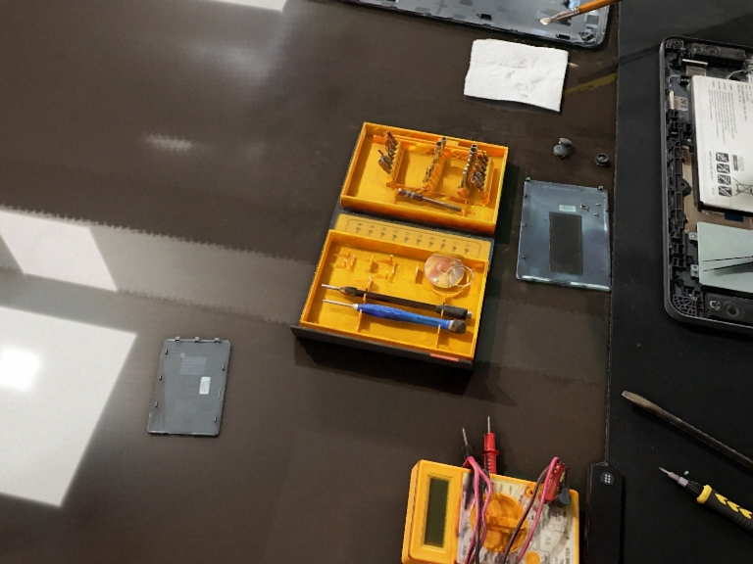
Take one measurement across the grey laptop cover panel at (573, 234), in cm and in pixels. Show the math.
Actual size ≈ 8.3 cm
Edges: (520, 230), (609, 238)
Size in the image = √((609 − 520)² + (238 − 230)²) = 89 px
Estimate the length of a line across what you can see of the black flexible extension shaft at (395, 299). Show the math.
Actual size ≈ 13.2 cm
Edges: (321, 285), (471, 315)
Size in the image = √((471 − 321)² + (315 − 285)²) = 153 px
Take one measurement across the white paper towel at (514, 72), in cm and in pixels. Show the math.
Actual size ≈ 10.3 cm
Edges: (469, 65), (563, 81)
Size in the image = √((563 − 469)² + (81 − 65)²) = 95 px
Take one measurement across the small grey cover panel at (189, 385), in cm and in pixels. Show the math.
Actual size ≈ 5.7 cm
Edges: (156, 381), (224, 391)
Size in the image = √((224 − 156)² + (391 − 381)²) = 69 px
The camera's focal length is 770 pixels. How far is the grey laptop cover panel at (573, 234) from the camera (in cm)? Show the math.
Depth = focal length × actual size ÷ size in the image = 770 × 8.3 ÷ 89 = 71.8 cm
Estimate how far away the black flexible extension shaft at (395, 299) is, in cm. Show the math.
Depth = focal length × actual size ÷ size in the image = 770 × 13.2 ÷ 153 = 66.4 cm
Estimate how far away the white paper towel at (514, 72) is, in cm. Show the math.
Depth = focal length × actual size ÷ size in the image = 770 × 10.3 ÷ 95 = 83.5 cm
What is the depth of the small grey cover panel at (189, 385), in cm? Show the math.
Depth = focal length × actual size ÷ size in the image = 770 × 5.7 ÷ 69 = 63.6 cm
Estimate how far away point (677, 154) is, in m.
0.76
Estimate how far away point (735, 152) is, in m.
0.76
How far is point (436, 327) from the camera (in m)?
0.65
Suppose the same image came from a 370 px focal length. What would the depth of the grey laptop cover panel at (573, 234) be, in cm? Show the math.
Depth = focal length × actual size ÷ size in the image = 370 × 8.3 ÷ 89 = 34.5 cm
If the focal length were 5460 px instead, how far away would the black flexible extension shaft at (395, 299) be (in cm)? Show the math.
Depth = focal length × actual size ÷ size in the image = 5460 × 13.2 ÷ 153 = 471.1 cm
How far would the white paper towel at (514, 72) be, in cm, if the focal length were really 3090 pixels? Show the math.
Depth = focal length × actual size ÷ size in the image = 3090 × 10.3 ÷ 95 = 335.0 cm
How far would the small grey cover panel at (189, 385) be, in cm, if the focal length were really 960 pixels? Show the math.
Depth = focal length × actual size ÷ size in the image = 960 × 5.7 ÷ 69 = 79.3 cm
